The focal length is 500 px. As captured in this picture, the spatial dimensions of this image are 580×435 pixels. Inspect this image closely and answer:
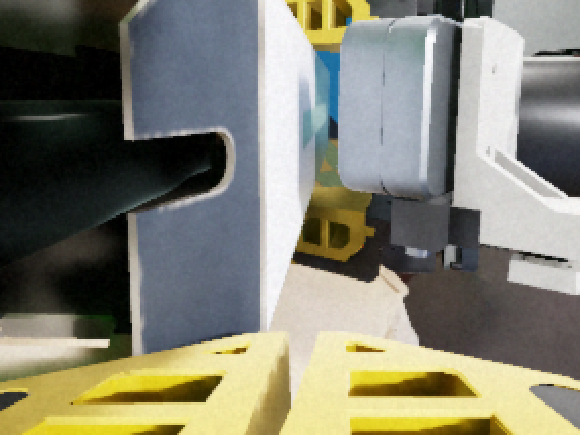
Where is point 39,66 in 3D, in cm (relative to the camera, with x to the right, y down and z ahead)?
(-11.1, -7.0, 23.2)

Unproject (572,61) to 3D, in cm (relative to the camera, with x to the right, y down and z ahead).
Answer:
(10.5, -5.8, 16.8)

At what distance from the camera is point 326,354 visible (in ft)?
0.185

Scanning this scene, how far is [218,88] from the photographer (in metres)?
0.067

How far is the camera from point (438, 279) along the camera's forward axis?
1348 mm

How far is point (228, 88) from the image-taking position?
6.9 centimetres

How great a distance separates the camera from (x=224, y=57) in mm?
67

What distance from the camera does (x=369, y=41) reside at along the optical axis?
0.108 metres

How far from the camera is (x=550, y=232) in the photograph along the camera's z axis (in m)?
0.102

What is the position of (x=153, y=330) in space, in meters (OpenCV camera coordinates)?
(-0.015, 0.013, 0.061)

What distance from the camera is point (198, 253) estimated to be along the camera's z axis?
67 mm

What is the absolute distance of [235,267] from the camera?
7.6cm

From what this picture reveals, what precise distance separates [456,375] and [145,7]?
1.93 inches
